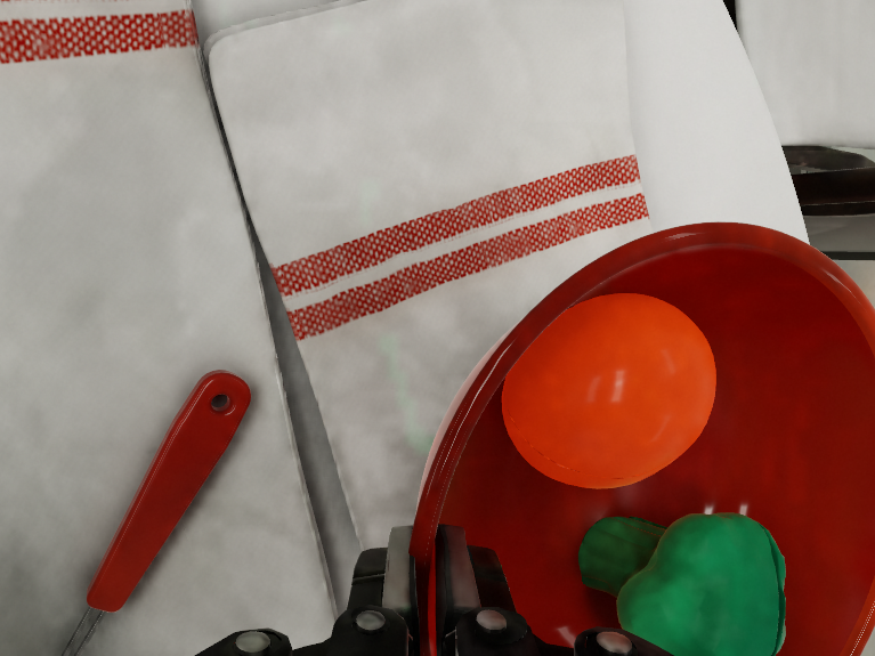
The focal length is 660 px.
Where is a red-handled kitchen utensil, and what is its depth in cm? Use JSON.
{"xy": [145, 535], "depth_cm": 19.0}
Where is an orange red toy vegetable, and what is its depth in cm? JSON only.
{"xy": [570, 414], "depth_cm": 15.5}
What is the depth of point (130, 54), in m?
0.179
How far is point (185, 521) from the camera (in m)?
0.200
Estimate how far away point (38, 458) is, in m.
0.183
